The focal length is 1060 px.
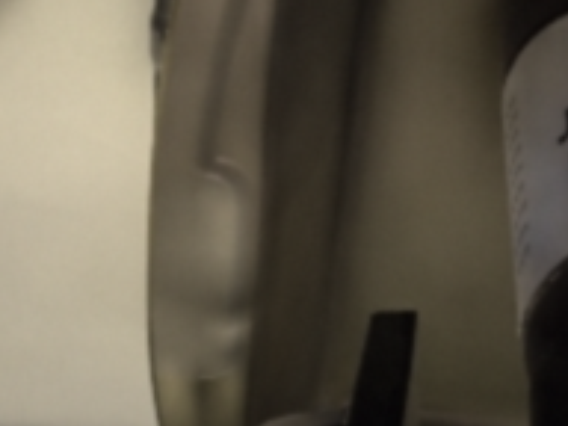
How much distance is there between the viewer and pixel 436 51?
8.68 inches

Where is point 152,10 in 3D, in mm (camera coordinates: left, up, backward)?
(30, 48, -253)

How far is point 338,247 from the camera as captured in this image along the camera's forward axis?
254 mm

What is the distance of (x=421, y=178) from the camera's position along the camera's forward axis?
9.54 inches

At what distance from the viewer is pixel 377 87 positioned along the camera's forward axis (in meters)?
0.228

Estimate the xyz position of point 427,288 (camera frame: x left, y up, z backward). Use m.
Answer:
(-0.036, -0.019, -0.263)

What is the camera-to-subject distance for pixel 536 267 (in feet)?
0.492

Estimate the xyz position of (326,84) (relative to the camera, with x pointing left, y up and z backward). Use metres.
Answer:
(-0.009, 0.025, -0.205)

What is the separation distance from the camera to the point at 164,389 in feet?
0.739

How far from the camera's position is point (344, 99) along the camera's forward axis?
22.1cm

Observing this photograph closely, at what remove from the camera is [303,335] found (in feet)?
0.830

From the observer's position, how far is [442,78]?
224 mm
